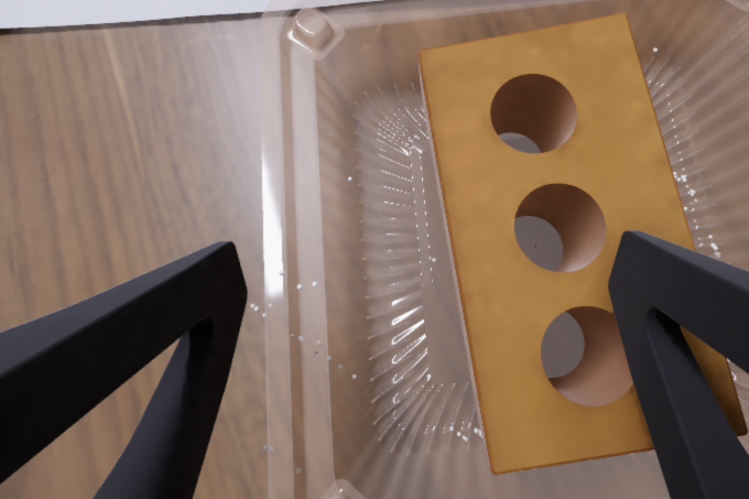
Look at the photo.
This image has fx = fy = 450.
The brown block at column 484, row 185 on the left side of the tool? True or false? False
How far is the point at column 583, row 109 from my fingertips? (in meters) 0.055 m
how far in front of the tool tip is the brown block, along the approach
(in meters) 0.023 m
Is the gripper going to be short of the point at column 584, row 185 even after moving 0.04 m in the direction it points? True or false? False
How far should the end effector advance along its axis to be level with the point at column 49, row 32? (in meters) 0.108 m
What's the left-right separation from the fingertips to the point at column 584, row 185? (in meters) Right: 0.037 m
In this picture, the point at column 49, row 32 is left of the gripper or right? Left
